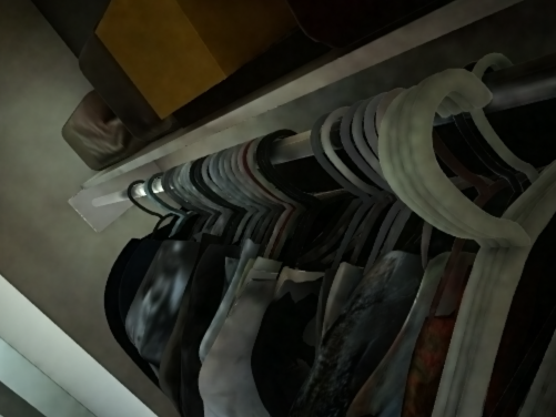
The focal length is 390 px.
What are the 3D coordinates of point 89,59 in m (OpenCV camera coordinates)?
(-0.329, -0.260, 0.691)

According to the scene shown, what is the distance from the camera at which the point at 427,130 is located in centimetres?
16.1

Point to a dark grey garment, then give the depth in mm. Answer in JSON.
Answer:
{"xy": [330, 280], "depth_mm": 400}

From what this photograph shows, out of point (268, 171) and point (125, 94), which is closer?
point (268, 171)

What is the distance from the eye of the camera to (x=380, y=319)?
0.37 m

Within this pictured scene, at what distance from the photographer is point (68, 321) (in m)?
1.22

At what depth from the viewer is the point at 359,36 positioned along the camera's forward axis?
31.3 cm

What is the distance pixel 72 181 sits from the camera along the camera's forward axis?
1.24 meters

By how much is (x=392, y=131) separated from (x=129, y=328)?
530mm

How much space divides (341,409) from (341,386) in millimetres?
23

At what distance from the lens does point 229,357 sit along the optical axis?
17.49 inches

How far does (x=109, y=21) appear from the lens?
55.5cm

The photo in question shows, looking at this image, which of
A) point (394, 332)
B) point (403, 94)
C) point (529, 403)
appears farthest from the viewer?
point (394, 332)

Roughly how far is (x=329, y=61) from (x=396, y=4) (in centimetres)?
7.7

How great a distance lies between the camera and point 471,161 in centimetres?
60.7

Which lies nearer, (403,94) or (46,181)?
(403,94)

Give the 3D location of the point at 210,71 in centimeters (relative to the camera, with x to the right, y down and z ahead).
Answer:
(-8.3, -16.9, 48.7)

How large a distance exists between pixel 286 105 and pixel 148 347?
483 millimetres
